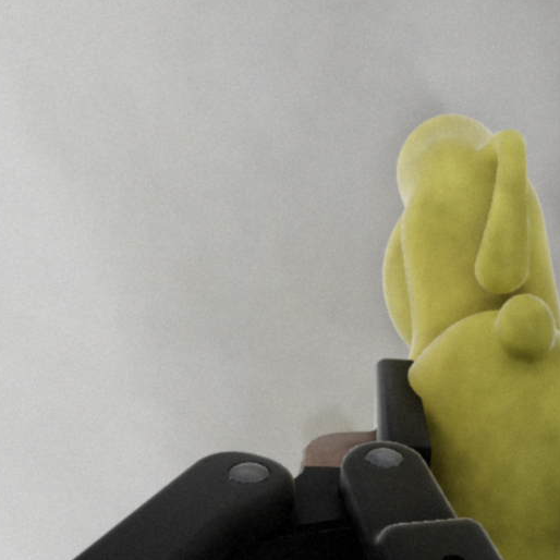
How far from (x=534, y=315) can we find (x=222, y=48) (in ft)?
0.418

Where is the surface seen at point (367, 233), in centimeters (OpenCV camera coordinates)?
(2.5, -1.3, 24.4)

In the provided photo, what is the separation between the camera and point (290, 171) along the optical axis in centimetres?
23.9

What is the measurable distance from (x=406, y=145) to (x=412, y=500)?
98 millimetres

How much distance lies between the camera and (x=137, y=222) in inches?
9.70

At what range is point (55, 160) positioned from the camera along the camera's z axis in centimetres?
24.2

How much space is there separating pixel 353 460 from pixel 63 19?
0.159 m

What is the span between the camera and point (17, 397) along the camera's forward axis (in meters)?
0.266

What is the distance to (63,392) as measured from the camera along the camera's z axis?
10.42 inches

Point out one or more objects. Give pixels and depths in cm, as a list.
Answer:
- yellow animal toy (546,458): 13.2 cm

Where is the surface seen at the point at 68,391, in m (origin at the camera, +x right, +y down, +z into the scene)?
(-0.062, 0.032, 0.265)

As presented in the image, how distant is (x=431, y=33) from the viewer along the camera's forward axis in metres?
0.225

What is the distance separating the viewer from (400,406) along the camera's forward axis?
0.141 metres

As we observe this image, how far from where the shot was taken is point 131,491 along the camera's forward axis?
27.4cm

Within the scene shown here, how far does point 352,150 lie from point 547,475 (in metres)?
0.124

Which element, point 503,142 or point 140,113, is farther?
point 140,113
